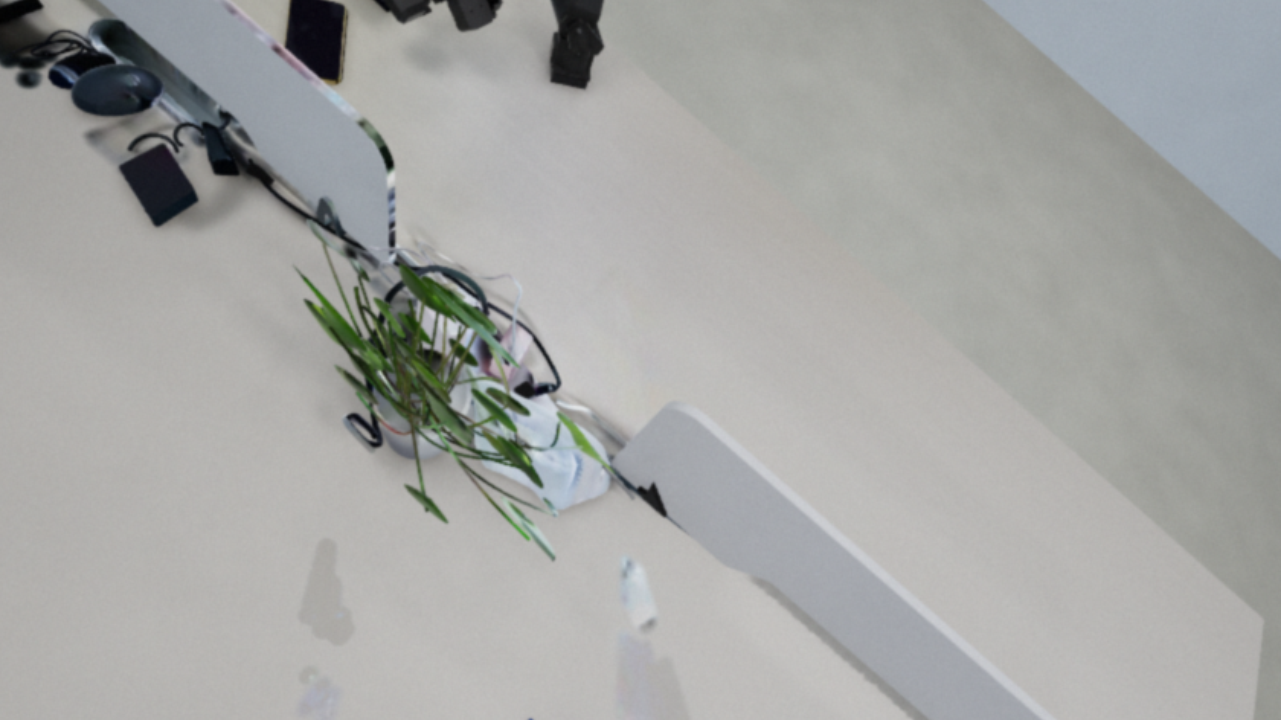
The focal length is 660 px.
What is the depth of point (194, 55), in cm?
78.7
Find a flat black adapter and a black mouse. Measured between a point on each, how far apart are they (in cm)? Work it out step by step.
Flat black adapter: pixel (163, 171), depth ≈ 82.3 cm
Black mouse: pixel (121, 87), depth ≈ 83.4 cm
Difference across the image ≈ 12.5 cm
Depth difference = 83.4 − 82.3 = 1.1 cm
Straight-line distance = √(difference across the image² + depth difference²) = √(12.5² + 1.1²) = 12.5 cm
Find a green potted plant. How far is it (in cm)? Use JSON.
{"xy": [407, 395], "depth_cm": 65.0}
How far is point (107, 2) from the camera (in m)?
0.824
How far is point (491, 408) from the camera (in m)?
0.621
